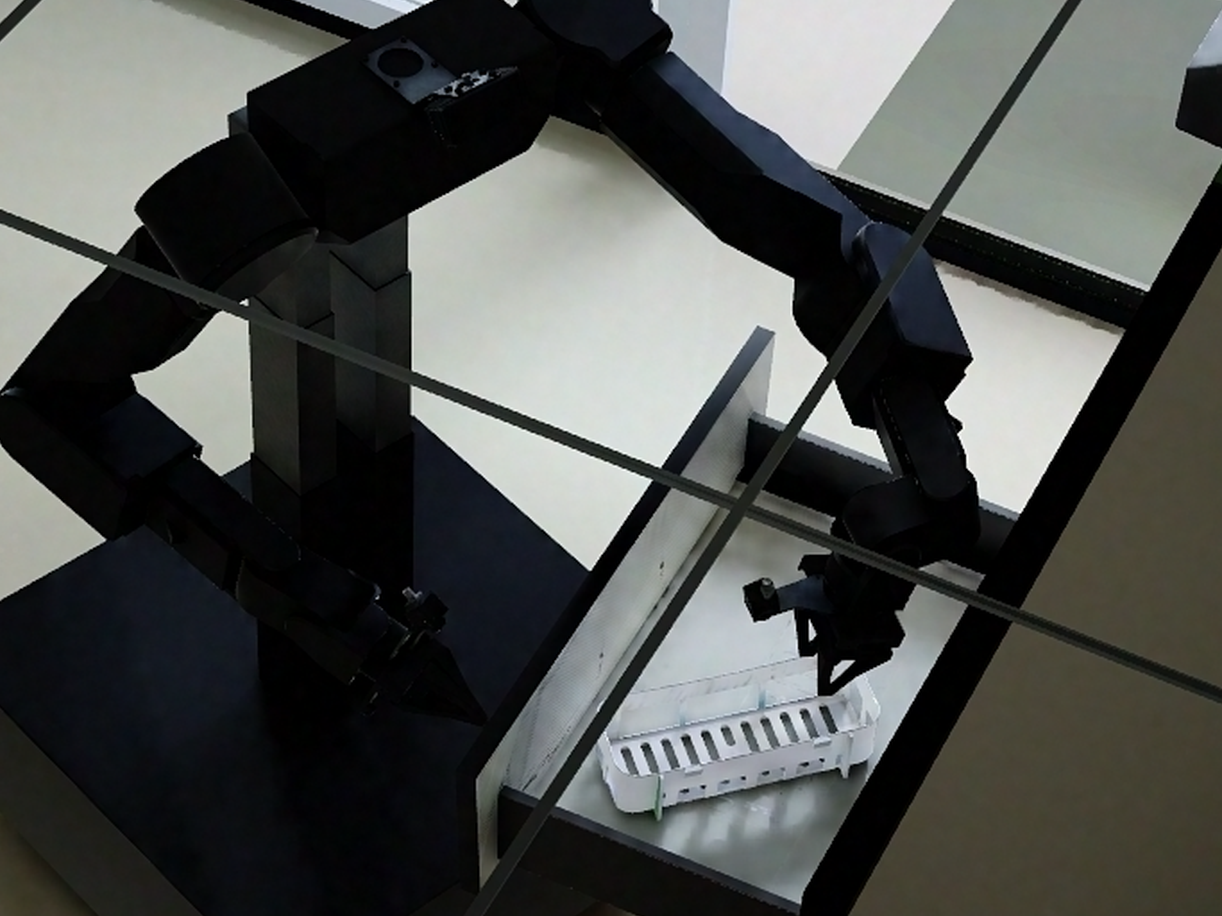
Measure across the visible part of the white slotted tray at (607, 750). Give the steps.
True size ≈ 26.5 cm
Edge pixels: (601, 766), (878, 703)
Size in pixels = √((878 − 601)² + (766 − 703)²) = 284 px
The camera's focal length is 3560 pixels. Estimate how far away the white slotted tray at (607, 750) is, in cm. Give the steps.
Distance from the camera = focal length × true size / size in pixels = 3560 × 26.5 / 284 = 332.2 cm
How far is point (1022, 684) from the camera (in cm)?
142.6
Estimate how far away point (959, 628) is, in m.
1.443
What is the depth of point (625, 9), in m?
3.229
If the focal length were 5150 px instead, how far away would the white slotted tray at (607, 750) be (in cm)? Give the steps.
Distance from the camera = focal length × true size / size in pixels = 5150 × 26.5 / 284 = 480.5 cm
